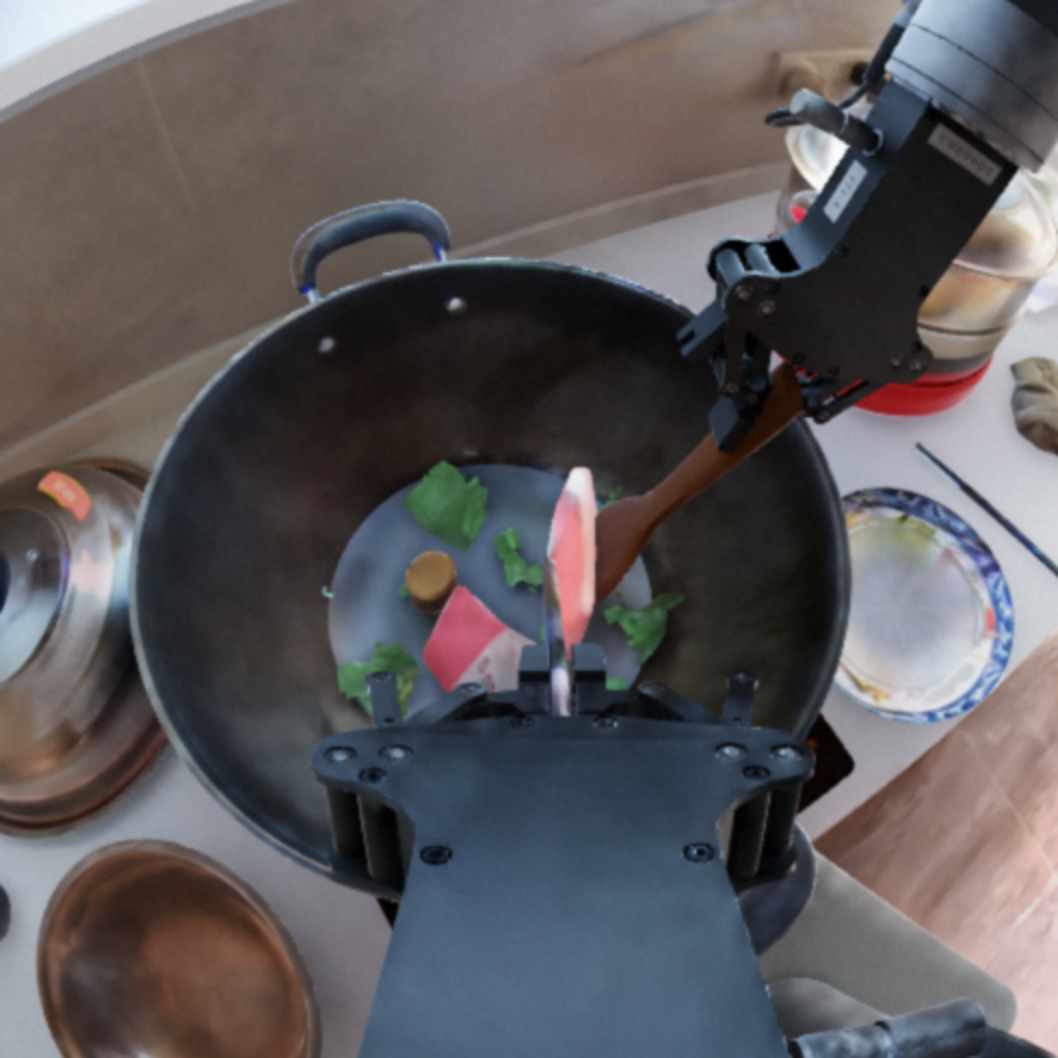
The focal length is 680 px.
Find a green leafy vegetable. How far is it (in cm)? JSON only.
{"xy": [438, 490], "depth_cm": 44.8}
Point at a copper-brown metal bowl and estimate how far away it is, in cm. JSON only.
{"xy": [169, 1004], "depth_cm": 31.2}
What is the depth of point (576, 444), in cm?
44.9
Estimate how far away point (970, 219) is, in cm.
17.5
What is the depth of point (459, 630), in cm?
37.2
